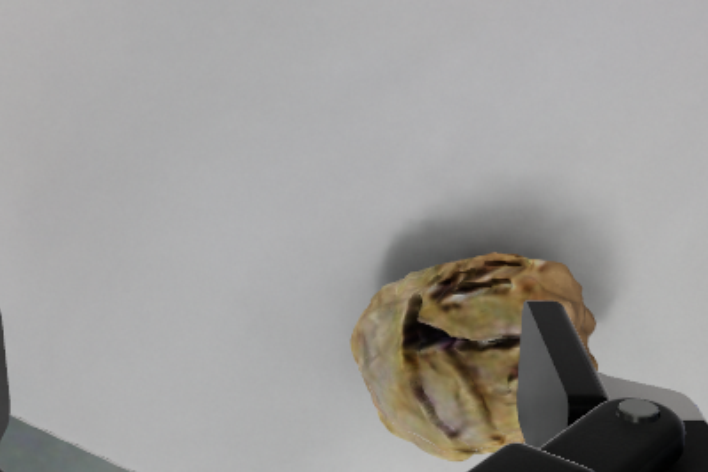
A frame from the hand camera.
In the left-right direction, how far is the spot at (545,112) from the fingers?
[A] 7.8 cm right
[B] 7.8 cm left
[A] 7.8 cm right
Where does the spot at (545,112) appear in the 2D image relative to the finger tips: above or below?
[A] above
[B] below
[A] above
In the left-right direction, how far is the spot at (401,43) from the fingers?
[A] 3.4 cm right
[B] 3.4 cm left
[A] 3.4 cm right
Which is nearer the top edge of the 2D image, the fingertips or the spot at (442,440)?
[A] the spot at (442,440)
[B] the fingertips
[B] the fingertips
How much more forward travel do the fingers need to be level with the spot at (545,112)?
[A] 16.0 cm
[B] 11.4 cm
[A] 16.0 cm
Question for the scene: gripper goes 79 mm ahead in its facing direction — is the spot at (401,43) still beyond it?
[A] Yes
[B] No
[A] Yes
